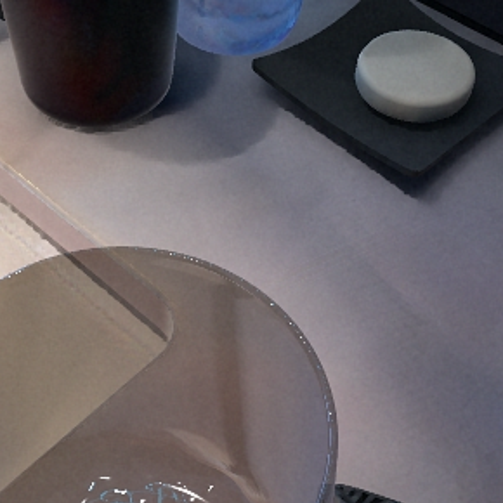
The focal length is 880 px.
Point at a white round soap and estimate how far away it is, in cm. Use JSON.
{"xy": [389, 71], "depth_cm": 32.4}
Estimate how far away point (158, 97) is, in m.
0.334
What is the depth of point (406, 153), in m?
0.311
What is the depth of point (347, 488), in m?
0.166
